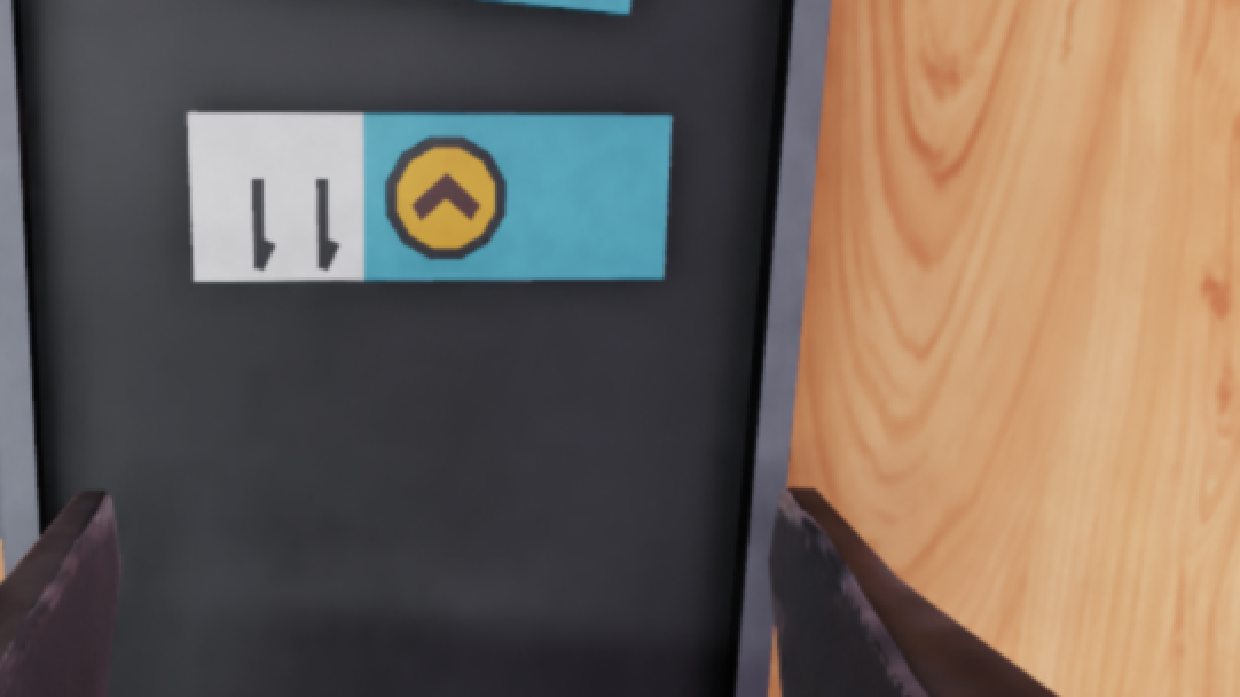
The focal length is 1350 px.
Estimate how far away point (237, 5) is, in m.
0.206
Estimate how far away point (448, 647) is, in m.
0.235
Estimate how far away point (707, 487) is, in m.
0.232
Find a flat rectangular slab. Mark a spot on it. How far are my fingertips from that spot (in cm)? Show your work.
Where the fingertips would meet: pixel (446, 583), depth ~ 18.9 cm
Flat rectangular slab: pixel (377, 182), depth ~ 21.2 cm
Ahead = object depth - fingertip depth = 21.2 - 18.9 = 2.3 cm
Right of the fingertips ~ -1.1 cm
Down from the fingertips ~ -6.1 cm
Total distance = sqrt(ahead**2 + right**2 + down**2) = sqrt(2.3**2 + (-1.1)**2 + (-6.1)**2) = 6.6 cm
